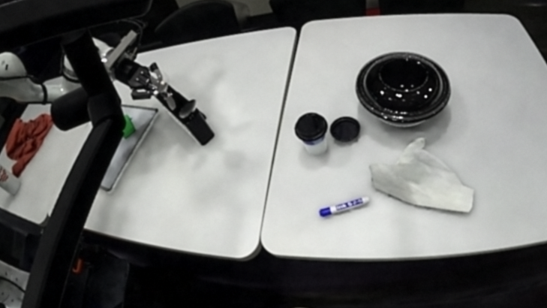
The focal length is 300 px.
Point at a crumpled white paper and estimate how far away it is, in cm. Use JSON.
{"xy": [413, 175], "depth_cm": 67.2}
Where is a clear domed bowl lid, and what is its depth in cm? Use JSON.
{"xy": [384, 94], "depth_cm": 73.0}
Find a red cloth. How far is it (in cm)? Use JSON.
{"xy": [22, 152], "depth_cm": 105.4}
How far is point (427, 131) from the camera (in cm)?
78.0
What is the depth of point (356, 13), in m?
1.377
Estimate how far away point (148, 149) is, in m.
0.912
